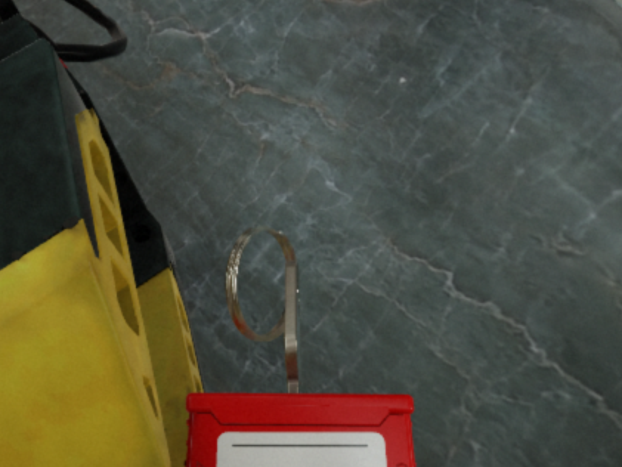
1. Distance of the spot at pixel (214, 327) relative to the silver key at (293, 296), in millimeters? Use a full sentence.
The estimated distance from the spot at pixel (214, 327) to the silver key at (293, 296) is 128mm.
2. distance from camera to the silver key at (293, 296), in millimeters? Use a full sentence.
The photo places the silver key at (293, 296) at a depth of 100mm.
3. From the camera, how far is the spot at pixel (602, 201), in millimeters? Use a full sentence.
The distance between the lens and the spot at pixel (602, 201) is 201mm.
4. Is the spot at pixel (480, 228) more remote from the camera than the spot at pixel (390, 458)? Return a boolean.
True
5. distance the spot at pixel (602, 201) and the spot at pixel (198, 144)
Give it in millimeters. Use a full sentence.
Measured in 3D, the distance from the spot at pixel (602, 201) to the spot at pixel (198, 144) is 169mm.
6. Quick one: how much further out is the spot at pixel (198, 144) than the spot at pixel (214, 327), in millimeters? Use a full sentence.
The depth offset of the spot at pixel (198, 144) relative to the spot at pixel (214, 327) is 46mm.
